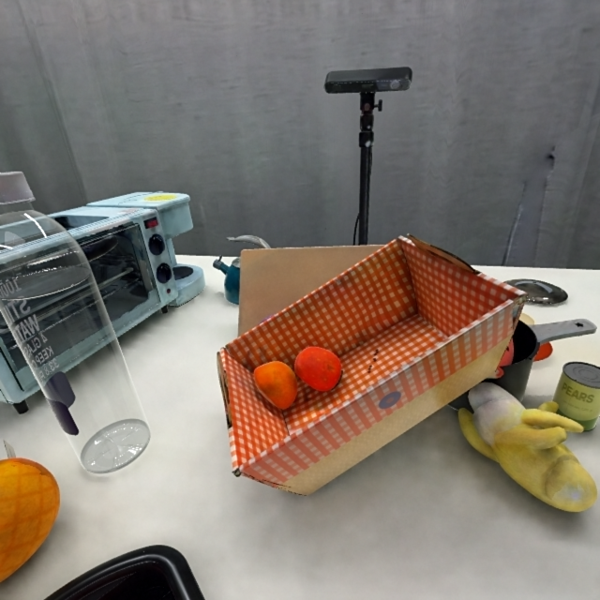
Query: Can the hand, opened 4.3 cm, get around the red orange toy fruit at 318,363? (Y/N)
Result: N
Query: Is the clear water bottle at 57,277 nearer the camera than the red orange toy fruit at 318,363, or is it the reverse?
Result: the clear water bottle
Query: What's the depth to the yellow banana plush at 499,438? [cm]
Result: 32 cm
